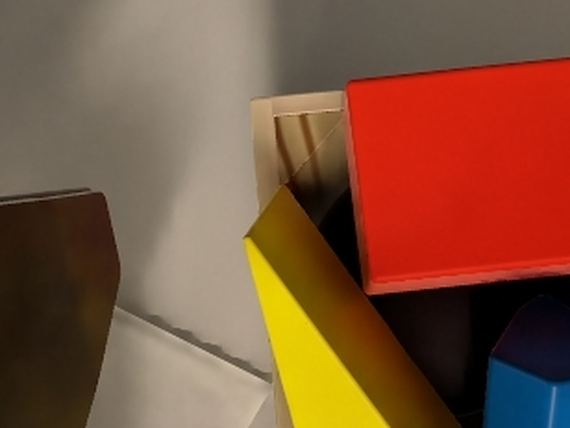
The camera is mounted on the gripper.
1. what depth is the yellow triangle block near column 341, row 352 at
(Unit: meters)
It's roughly 0.20 m from the lens.
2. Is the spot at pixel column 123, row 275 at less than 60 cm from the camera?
yes
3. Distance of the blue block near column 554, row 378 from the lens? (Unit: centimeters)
The camera is 19 cm from the blue block near column 554, row 378.
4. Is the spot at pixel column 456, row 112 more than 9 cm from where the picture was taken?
yes
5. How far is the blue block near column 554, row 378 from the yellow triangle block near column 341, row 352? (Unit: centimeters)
About 3 cm apart.
